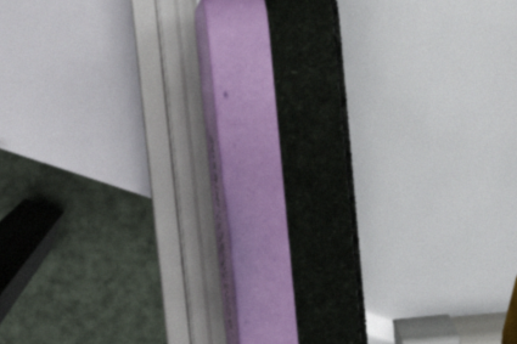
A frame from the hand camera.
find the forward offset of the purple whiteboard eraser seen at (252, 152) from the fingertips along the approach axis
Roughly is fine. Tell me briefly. Around 0.07 metres to go.
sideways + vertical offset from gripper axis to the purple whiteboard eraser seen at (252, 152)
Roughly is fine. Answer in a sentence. It's 0.01 metres to the right and 0.02 metres down.
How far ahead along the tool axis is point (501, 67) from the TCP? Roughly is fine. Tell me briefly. 0.12 metres or so.
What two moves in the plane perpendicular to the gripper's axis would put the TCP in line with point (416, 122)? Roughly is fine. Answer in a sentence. To center point (416, 122) on the tool axis, the gripper moves 0.06 metres to the right and 0.04 metres down.
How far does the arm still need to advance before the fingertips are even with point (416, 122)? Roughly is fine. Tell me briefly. About 0.11 metres along the axis.
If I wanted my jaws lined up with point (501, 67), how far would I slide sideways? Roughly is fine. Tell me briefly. Something like 0.08 metres to the right.
